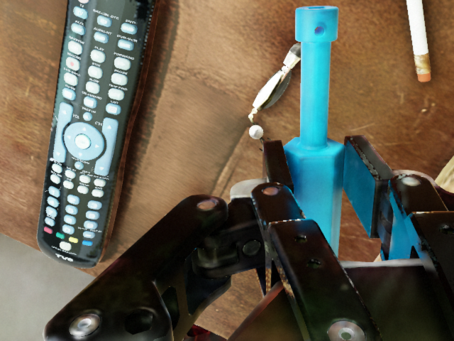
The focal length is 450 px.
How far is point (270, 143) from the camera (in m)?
0.164
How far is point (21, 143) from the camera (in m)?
0.320
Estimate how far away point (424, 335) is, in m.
0.080
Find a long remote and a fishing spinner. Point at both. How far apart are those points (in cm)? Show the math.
Long remote: pixel (113, 58), depth ~ 25.6 cm
Fishing spinner: pixel (266, 98), depth ~ 27.2 cm
Gap across the image ~ 9.1 cm
Depth gap = 27.2 - 25.6 = 1.6 cm
Distance = sqrt(gap across the image**2 + depth gap**2) = sqrt(9.1**2 + 1.6**2) = 9.2 cm
